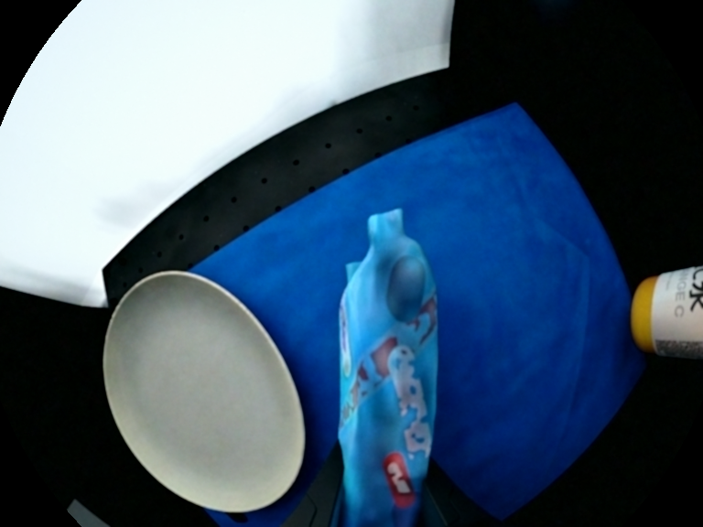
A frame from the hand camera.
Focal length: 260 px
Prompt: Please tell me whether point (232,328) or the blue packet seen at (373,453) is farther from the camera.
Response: point (232,328)

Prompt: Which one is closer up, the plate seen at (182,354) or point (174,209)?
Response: Going with the plate seen at (182,354).

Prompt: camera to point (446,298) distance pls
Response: 172mm from the camera.

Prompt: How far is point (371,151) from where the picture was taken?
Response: Approximately 196mm.

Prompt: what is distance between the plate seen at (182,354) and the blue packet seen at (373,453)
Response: Around 179mm.

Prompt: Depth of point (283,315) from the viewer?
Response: 176mm.

